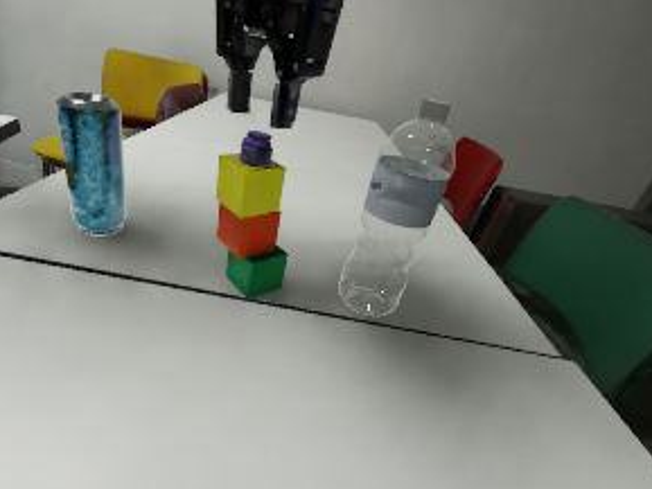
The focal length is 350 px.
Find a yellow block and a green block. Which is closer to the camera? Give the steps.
Yellow block: at (256, 183), depth ≈ 34.0 cm
Green block: at (256, 267), depth ≈ 38.1 cm
Compare the depths: 34.0 < 38.1
Closer to the camera: yellow block
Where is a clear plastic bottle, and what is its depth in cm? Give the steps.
Location: (375, 267)
Opposite edges: (356, 310), (440, 101)
Span in the image = √((440 - 356)² + (310 - 101)²) = 225 px
Real span ≈ 22.8 cm
Depth = focal length × real span / span in the image = 350 × 22.8 / 225 = 35.5 cm
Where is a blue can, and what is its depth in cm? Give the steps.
Location: (82, 127)
Opposite edges: (87, 92), (96, 236)
Span in the image = √((96 - 87)² + (236 - 92)²) = 144 px
Real span ≈ 17.3 cm
Depth = focal length × real span / span in the image = 350 × 17.3 / 144 = 42.0 cm
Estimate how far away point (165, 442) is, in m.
0.251
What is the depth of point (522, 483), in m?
0.268
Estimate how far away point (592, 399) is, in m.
0.355
